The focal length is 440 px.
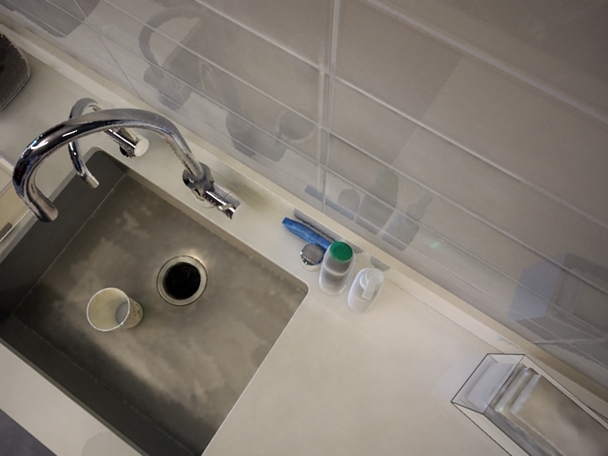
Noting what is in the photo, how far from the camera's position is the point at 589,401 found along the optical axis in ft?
2.442

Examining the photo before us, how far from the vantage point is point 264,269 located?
102.6cm

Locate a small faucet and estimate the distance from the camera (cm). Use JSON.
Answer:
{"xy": [123, 137], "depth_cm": 84.9}

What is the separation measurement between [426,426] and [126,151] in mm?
791

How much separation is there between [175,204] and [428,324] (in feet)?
2.058

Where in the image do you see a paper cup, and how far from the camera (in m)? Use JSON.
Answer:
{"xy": [103, 312], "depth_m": 0.955}

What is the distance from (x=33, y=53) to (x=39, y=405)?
0.736m

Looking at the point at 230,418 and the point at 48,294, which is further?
the point at 48,294

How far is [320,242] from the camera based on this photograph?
31.73 inches

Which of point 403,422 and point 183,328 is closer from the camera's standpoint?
point 403,422

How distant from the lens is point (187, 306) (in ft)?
3.334

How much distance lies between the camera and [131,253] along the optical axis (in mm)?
1047

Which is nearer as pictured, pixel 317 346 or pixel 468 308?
pixel 468 308

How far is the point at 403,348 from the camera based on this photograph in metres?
0.813

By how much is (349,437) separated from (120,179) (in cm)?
79.0

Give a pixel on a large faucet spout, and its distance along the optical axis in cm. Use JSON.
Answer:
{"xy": [42, 143], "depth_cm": 52.3}

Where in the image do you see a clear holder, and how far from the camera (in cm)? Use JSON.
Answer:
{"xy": [522, 410], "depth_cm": 61.8}

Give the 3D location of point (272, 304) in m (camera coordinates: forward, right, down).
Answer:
(1.006, -0.072, 0.173)

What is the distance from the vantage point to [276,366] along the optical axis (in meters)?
0.810

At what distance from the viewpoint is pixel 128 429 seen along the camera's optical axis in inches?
33.23

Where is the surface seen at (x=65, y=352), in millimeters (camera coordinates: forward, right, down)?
(987, -532, 278)
